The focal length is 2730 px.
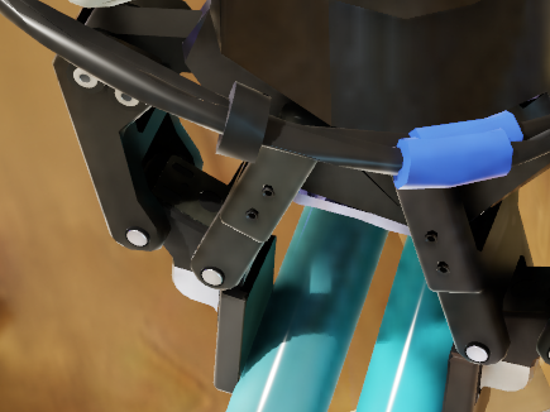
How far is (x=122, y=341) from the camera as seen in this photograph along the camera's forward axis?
64.57 inches

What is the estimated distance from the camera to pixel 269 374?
0.632 meters

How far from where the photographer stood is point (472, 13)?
20.15 inches

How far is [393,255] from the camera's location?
1.659 meters

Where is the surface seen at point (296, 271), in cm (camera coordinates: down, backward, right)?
(1.5, -63.9, 0.5)

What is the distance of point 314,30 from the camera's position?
515mm

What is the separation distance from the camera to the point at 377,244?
64.5 centimetres

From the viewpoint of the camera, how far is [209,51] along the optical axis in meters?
0.565

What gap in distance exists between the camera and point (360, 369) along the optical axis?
1625 millimetres

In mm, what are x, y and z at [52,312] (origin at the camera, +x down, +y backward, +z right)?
(65, -1651, -135)

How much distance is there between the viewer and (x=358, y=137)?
473 mm
